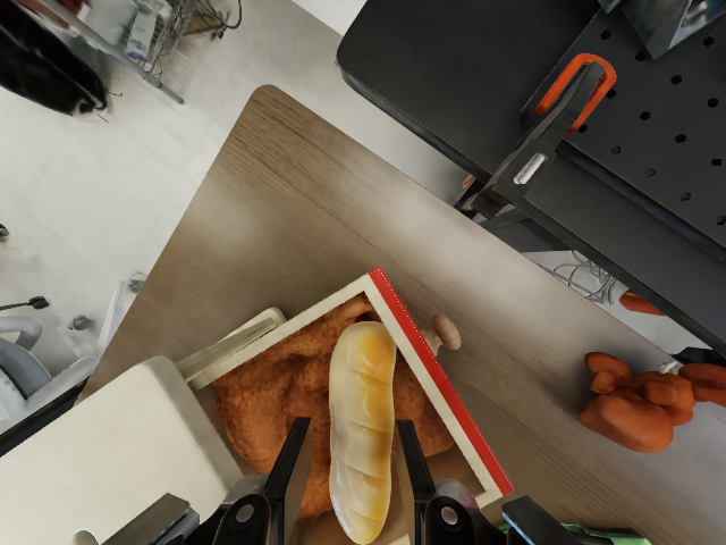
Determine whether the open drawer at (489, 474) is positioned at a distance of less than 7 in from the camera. Yes
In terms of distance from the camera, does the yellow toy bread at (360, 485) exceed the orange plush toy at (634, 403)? No
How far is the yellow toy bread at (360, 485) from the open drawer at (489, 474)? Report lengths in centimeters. 5.6 cm
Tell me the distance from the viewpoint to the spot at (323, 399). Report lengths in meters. 0.125 m
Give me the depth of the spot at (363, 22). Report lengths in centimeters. 16.6 cm
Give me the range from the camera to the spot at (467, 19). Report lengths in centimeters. 15.8 cm
